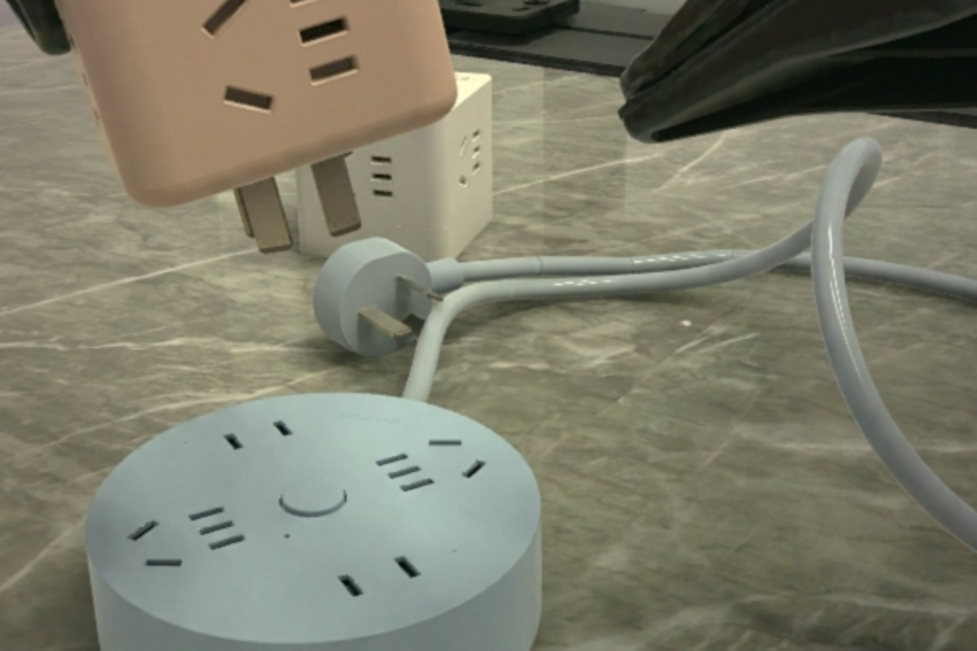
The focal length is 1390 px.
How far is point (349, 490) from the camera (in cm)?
30.9
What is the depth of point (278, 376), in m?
0.429
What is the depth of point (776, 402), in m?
0.399
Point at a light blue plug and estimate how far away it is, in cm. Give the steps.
Location: (384, 316)
Opposite edges: (368, 357), (399, 246)
Apparent size = √((399 − 368)² + (357 − 246)²) = 115 px
Actual size ≈ 3.6 cm
Distance = focal length × actual size / apparent size = 1390 × 3.6 / 115 = 43.5 cm
